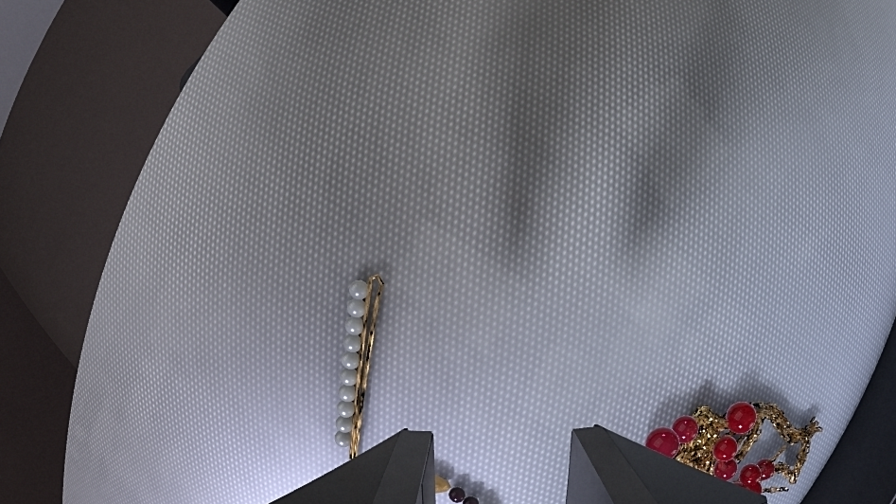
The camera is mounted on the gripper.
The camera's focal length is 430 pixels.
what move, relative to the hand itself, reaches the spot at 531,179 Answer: Head 0.5 inches right, 2.7 inches up and 2.0 inches forward.
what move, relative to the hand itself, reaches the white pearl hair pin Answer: Head 1.5 inches left, 1.2 inches up and 1.7 inches forward.
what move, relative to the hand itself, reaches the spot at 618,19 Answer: Head 1.7 inches right, 5.0 inches up and 2.0 inches forward.
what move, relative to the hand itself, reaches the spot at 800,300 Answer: Head 4.6 inches right, 1.1 inches up and 2.0 inches forward.
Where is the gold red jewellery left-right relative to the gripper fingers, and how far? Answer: Roughly 2.4 inches right for the gold red jewellery.
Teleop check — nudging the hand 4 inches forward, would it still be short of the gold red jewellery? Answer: no
